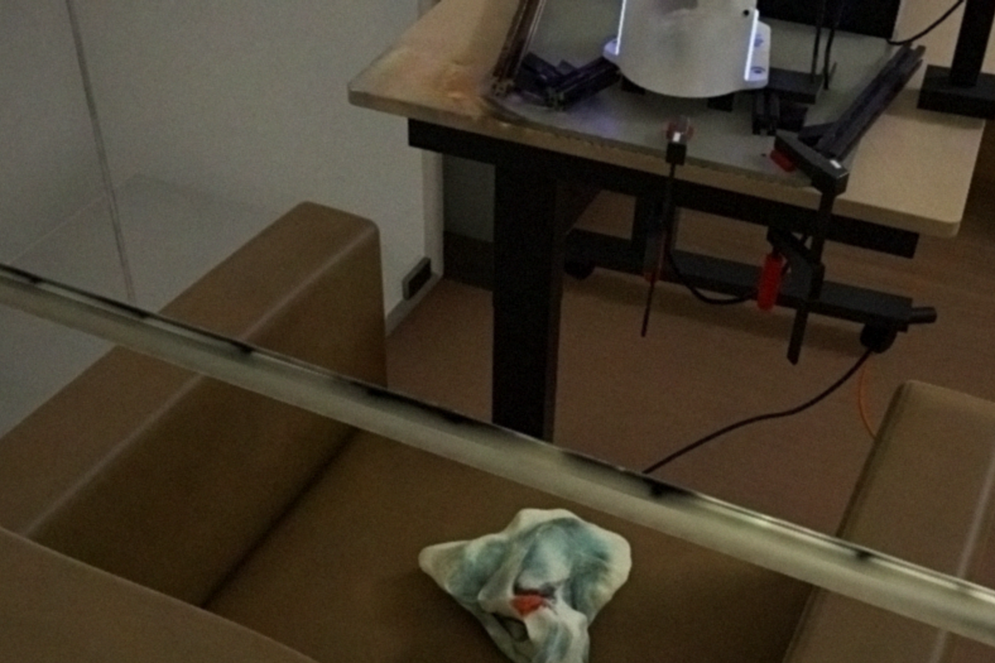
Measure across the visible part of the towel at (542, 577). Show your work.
Actual size ≈ 15.4 cm
Endpoints: (486, 630), (598, 526)
Size in the image = √((598 − 486)² + (630 − 526)²) = 153 px
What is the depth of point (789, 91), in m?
1.39
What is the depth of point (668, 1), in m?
1.33
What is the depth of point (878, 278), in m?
2.50
